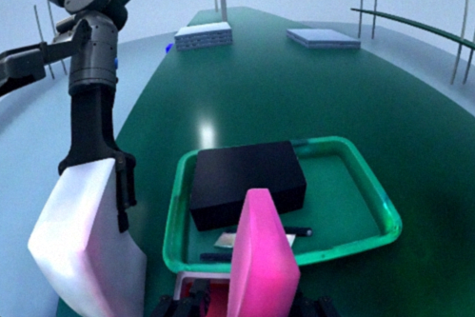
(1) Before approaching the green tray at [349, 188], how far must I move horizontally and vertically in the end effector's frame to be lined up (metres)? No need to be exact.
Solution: 0.15 m right; 0.03 m up
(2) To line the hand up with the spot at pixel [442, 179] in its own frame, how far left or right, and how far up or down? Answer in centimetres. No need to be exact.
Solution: 34 cm right; 3 cm up
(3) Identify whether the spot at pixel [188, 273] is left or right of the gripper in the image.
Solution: left
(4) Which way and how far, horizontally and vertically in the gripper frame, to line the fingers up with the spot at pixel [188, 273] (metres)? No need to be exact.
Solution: 0.05 m left; 0.03 m down
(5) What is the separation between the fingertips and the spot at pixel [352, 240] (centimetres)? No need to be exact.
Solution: 18 cm
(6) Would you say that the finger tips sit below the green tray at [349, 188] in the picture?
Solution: yes
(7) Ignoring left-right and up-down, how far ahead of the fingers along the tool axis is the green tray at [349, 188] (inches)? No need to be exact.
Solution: 7 in
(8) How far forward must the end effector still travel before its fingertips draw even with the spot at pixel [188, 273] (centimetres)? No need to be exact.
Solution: 6 cm
